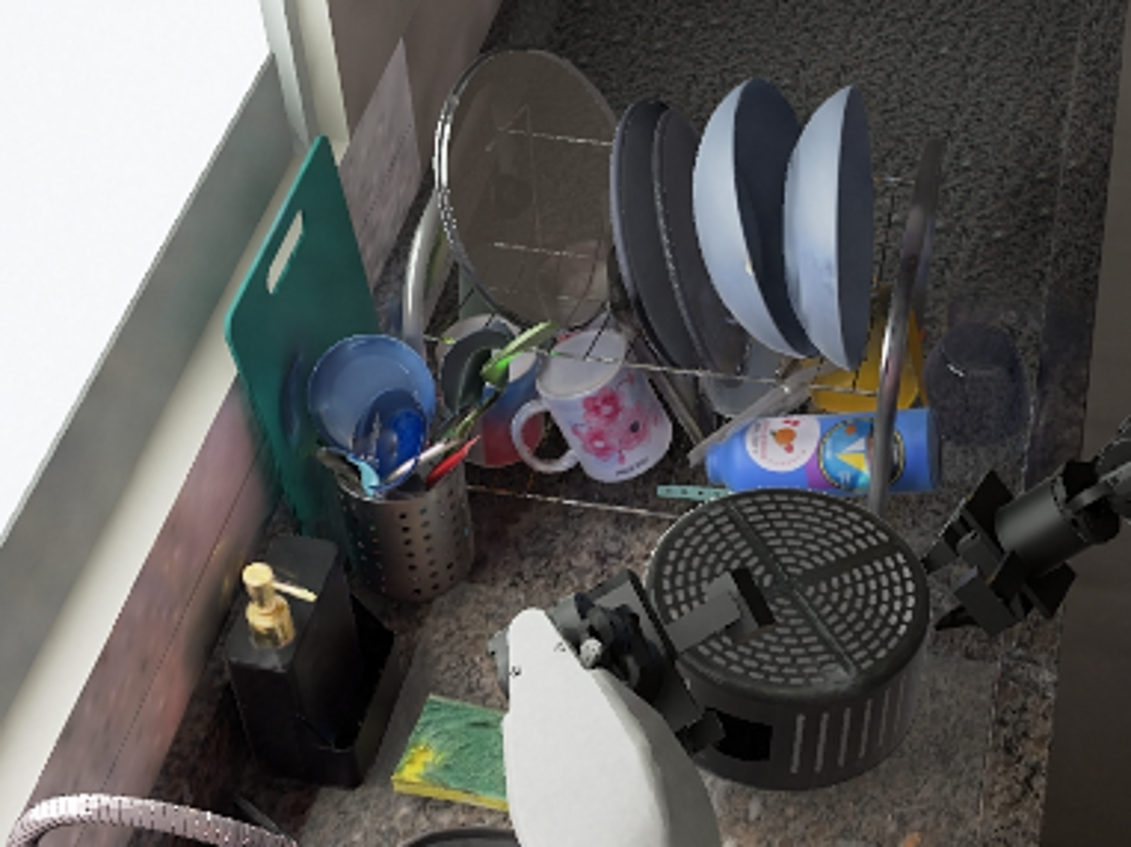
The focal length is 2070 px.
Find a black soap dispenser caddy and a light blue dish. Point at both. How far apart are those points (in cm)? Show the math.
Black soap dispenser caddy: at (282, 655), depth ≈ 140.7 cm
Light blue dish: at (830, 170), depth ≈ 143.6 cm
Gap across the image ≈ 50.1 cm
Depth gap = 143.6 - 140.7 = 2.9 cm
Total distance = √(gap across the image² + depth gap²) = √(50.1² + 2.9²) = 50.2 cm
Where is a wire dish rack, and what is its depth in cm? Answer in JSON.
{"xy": [925, 179], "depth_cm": 156.7}
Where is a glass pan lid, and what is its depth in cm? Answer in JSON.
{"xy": [510, 232], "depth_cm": 155.5}
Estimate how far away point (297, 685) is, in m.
1.424
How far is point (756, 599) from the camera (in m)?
1.336
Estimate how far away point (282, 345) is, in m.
1.489
